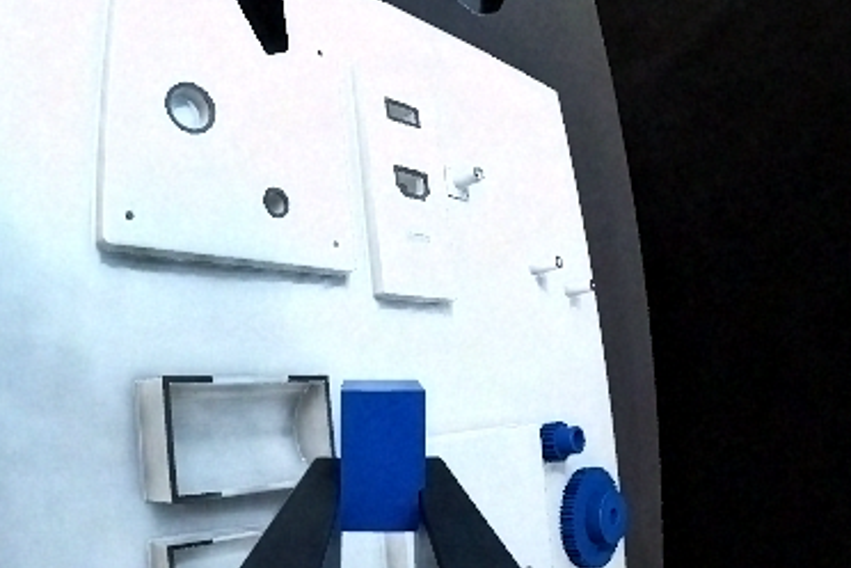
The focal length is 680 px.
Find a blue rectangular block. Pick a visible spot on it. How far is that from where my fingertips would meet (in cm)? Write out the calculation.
Where the fingertips would meet: pixel (370, 480), depth ≈ 10.6 cm
Blue rectangular block: pixel (376, 434), depth ≈ 9.4 cm
Forward = object depth - fingertip depth = 9.4 - 10.6 = -1.2 cm
Right of the fingertips ≈ 0.1 cm
Down from the fingertips ≈ -1.1 cm
Total distance = √(forward² + right² + down²) = √((-1.2)² + 0.1² + (-1.1)²) = 1.6 cm
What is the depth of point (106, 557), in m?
0.188
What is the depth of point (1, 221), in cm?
19.0
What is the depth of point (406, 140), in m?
0.322
